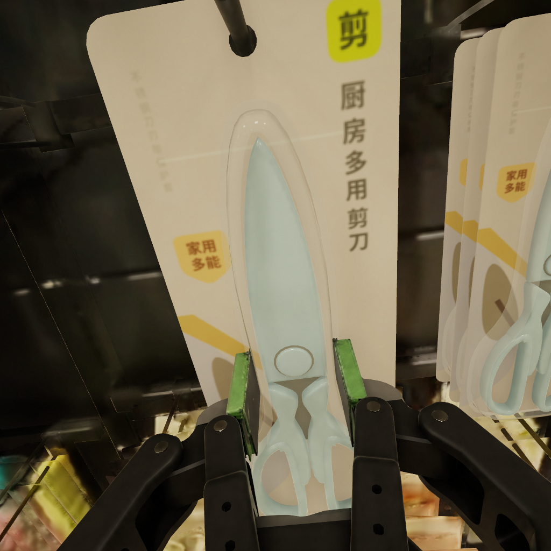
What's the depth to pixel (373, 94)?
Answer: 11.1 centimeters
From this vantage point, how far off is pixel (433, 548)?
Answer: 30.9 centimeters
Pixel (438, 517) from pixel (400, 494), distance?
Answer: 28.9 centimeters
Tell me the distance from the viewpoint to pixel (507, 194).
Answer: 20.2 centimeters
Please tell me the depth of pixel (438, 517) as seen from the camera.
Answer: 29.7 centimeters
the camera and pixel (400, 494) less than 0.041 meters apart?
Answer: No
